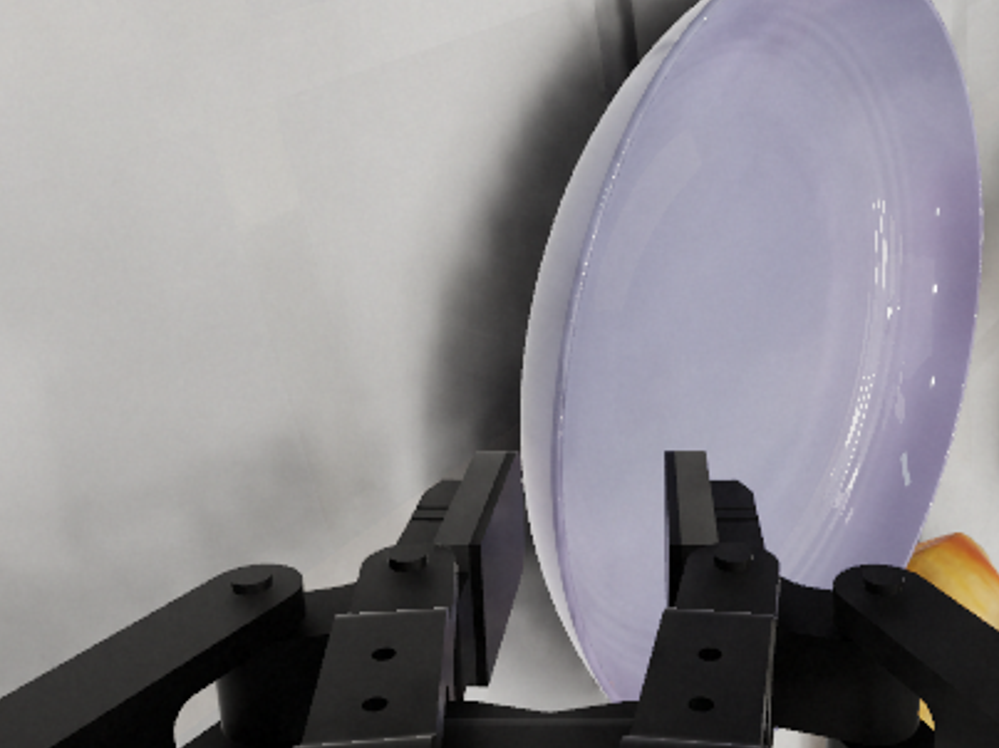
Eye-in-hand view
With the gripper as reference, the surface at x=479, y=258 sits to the left.
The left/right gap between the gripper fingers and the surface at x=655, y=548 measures 0.9 centimeters to the right.
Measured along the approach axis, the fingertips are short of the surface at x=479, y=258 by 5.6 centimeters.
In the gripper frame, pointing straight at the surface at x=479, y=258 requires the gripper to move up.
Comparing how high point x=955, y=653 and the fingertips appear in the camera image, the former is lower.
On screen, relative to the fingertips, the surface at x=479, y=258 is higher.
